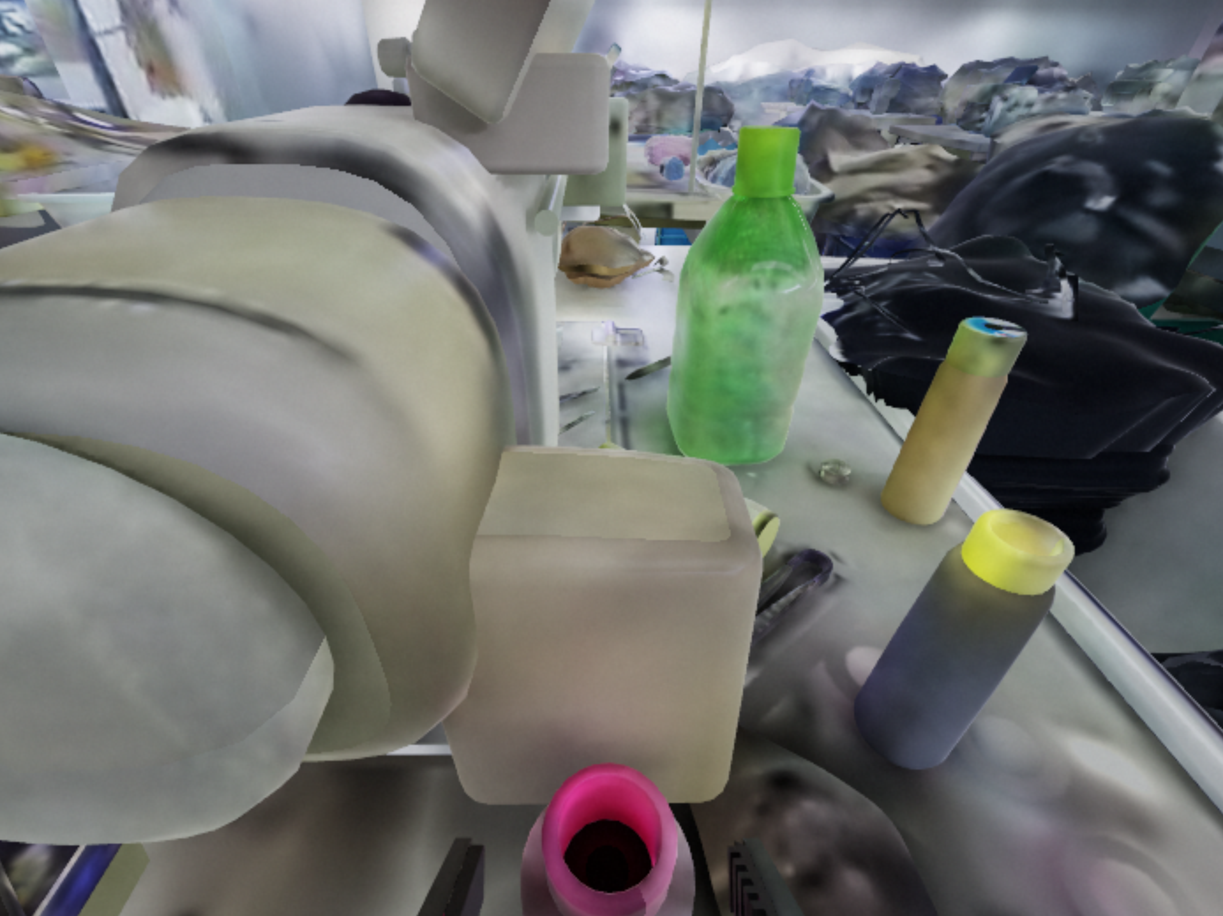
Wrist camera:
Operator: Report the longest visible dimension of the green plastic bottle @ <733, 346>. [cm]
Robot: 16.7 cm
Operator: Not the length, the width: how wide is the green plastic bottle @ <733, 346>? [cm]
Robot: 9.1 cm
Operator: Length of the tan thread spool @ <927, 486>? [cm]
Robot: 12.5 cm
